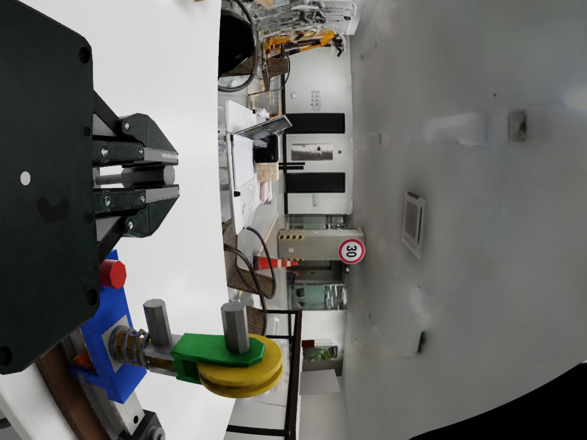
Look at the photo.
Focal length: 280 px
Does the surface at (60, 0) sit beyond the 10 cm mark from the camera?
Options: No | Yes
Yes

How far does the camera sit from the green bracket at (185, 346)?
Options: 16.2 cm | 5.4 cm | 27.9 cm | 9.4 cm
16.2 cm

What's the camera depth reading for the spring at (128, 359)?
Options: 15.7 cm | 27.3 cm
15.7 cm

